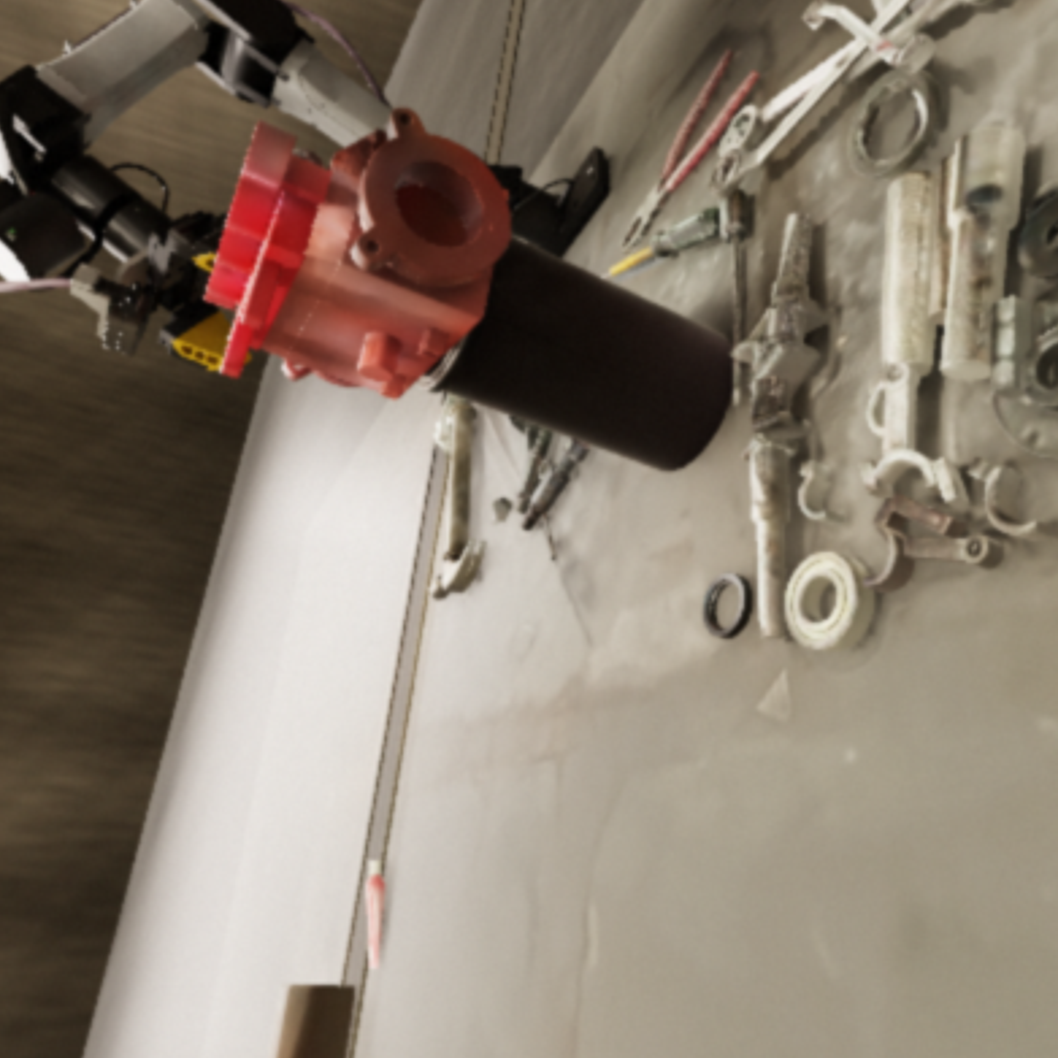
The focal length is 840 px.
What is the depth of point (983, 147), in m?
0.421
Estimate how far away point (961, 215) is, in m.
0.422
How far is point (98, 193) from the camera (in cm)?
71.2
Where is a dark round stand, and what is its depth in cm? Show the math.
Pixel: (642, 404)
Edge pixels: (555, 432), (623, 286)
Size in pixels = sqrt((623 - 555)^2 + (432 - 286)^2) = 161 px
Real size ≈ 11.4 cm
Distance = focal length * real size / size in pixels = 840 * 11.4 / 161 = 59.5 cm
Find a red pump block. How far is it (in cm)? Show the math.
Pixel: (353, 234)
Edge pixels: (227, 215), (487, 292)
Size in pixels = sqrt((487 - 227)^2 + (292 - 215)^2) = 271 px
Real size ≈ 14.8 cm
Distance = focal length * real size / size in pixels = 840 * 14.8 / 271 = 45.9 cm
